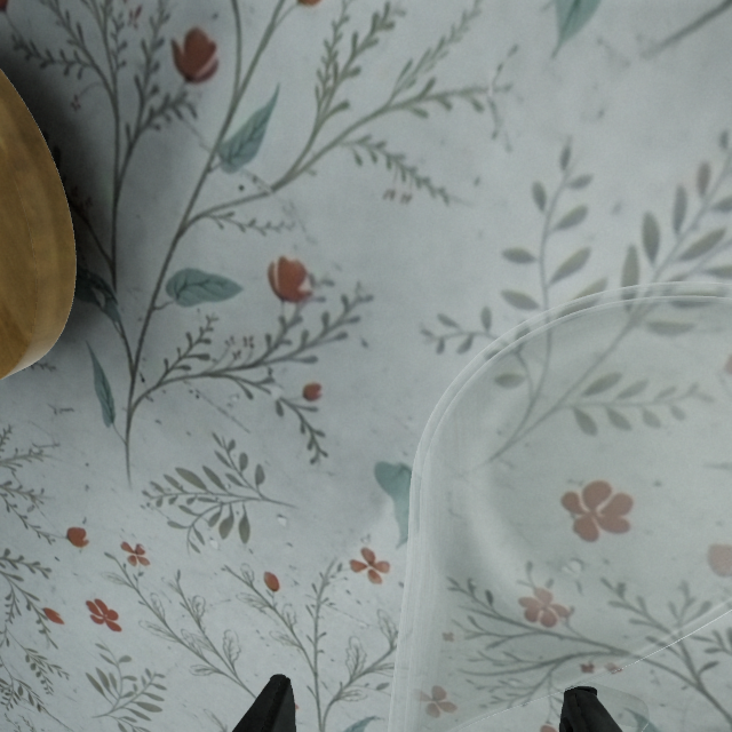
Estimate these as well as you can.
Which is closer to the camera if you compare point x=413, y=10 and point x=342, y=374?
Point x=413, y=10
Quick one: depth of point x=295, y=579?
189 mm
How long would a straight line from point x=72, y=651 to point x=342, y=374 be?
202 mm
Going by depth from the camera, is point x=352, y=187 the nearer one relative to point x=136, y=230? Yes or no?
Yes
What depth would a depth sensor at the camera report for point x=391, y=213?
130 mm
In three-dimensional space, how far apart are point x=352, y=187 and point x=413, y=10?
36 mm
